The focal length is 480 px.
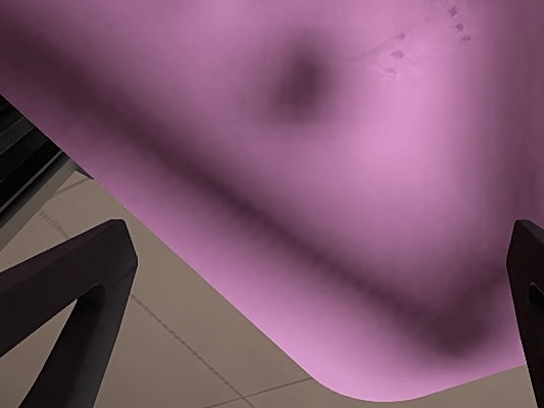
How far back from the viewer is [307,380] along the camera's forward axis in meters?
1.416

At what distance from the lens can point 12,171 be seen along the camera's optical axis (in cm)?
49.0

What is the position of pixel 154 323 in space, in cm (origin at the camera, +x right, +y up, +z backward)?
(-28.6, -30.2, -135.0)

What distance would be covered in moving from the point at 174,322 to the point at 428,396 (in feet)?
2.435

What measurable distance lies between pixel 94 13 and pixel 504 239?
0.249 meters

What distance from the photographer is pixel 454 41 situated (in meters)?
0.205

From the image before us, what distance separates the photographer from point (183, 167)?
27.9 centimetres

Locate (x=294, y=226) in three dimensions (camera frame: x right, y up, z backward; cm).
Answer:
(1.6, -1.3, -29.3)

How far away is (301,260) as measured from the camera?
0.309m

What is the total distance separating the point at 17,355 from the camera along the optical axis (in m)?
1.524

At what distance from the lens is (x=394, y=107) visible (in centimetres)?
23.2

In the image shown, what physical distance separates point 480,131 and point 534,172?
0.138 feet

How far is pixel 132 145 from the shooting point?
0.904ft

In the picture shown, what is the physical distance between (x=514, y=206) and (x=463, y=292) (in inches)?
2.95

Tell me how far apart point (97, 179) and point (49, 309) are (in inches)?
8.32

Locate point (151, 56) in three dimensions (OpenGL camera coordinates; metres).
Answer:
(-0.056, 0.072, -0.240)

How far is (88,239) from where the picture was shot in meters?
0.105

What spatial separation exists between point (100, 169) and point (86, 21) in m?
0.085
